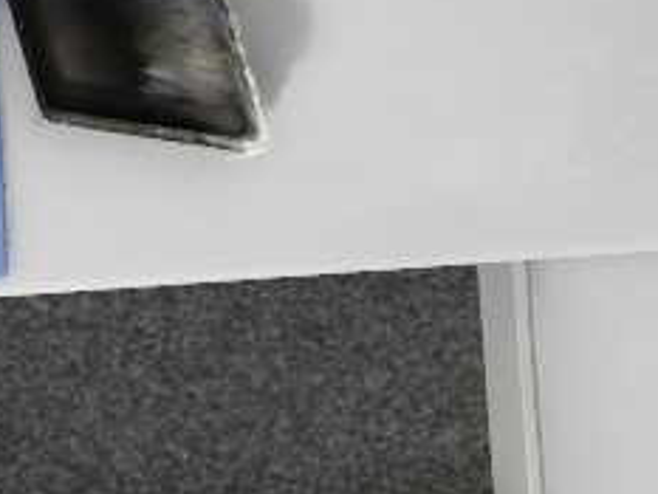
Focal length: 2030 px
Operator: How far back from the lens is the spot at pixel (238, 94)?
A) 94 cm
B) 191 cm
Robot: A
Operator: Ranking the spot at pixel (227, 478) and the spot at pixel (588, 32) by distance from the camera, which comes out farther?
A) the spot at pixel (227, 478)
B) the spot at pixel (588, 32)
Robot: A
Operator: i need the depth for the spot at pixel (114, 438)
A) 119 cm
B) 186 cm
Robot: B
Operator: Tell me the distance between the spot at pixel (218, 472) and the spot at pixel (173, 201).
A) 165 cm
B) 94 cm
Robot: B
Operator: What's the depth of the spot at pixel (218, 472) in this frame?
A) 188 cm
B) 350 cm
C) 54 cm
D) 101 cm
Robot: A
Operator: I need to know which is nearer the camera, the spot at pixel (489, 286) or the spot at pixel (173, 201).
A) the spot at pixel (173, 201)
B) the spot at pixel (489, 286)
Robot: A
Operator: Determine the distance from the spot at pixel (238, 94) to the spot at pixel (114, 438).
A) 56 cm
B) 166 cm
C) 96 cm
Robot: C
